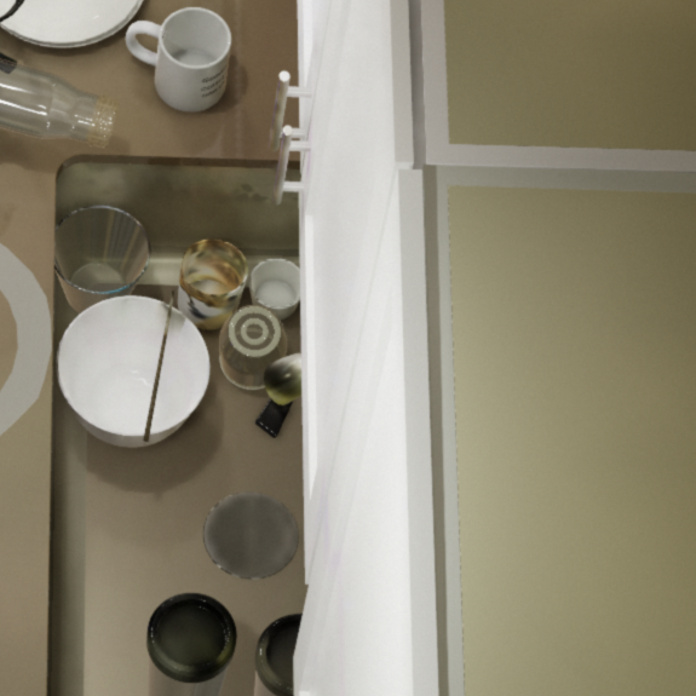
<question>Length of the straight line joining the glass jar at (40, 91) and the white mug at (200, 68)?</question>
<answer>0.19 m</answer>
<question>What's the spatial distance between the point at (541, 478) and the marbled cylinder at (226, 275)?</question>
<answer>1.86 m</answer>
<question>Is the gap between the camera and the glass jar at (40, 91) smaller than 7 m?</question>
<answer>Yes</answer>
<question>Which is closest to the camera between the point at (628, 242) and the marbled cylinder at (226, 275)?</question>
<answer>The point at (628, 242)</answer>
<question>Using depth, how far is the point at (383, 498) from the point at (303, 643)?</question>
<answer>0.60 m</answer>
